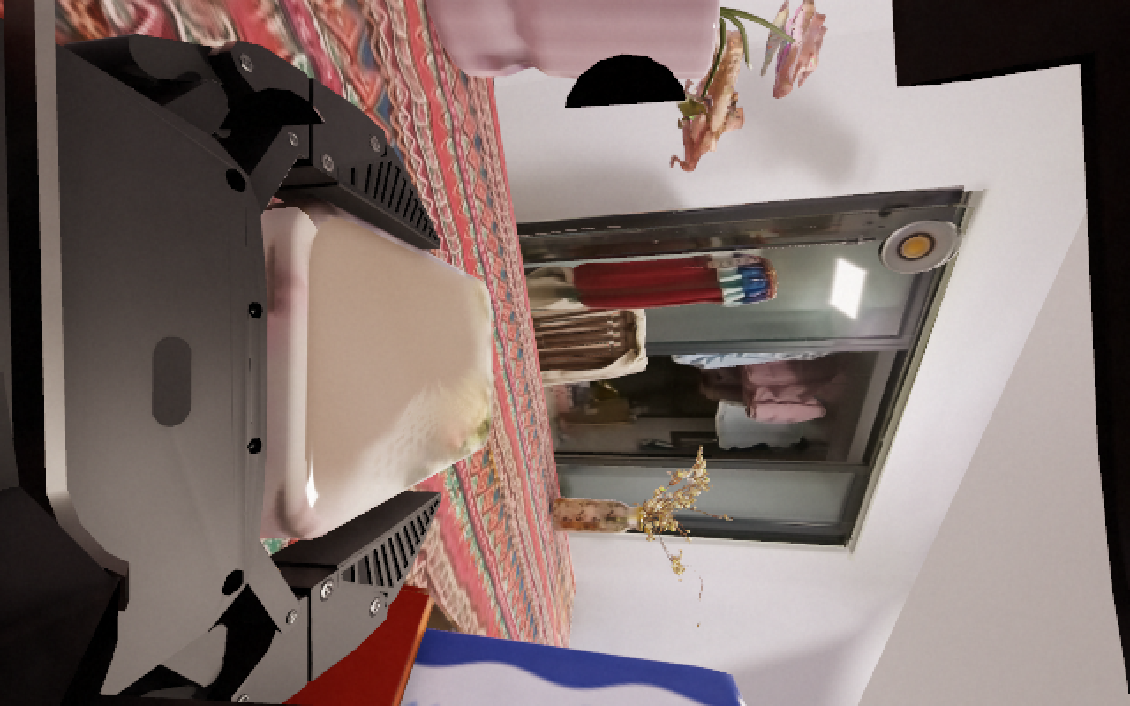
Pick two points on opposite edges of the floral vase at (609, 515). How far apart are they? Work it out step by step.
Real size ≈ 18.7 cm
Opposite edges: (553, 515), (642, 515)
Size in pixels = 642 - 553 = 89 px
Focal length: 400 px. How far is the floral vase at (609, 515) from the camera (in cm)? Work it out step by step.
Distance from the camera = focal length * real size / size in pixels = 400 * 18.7 / 89 = 84.0 cm
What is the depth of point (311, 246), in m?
0.117
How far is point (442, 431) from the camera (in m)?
0.192
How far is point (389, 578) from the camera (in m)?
0.139
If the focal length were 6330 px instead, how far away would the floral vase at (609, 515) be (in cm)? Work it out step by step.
Distance from the camera = focal length * real size / size in pixels = 6330 * 18.7 / 89 = 1330.0 cm
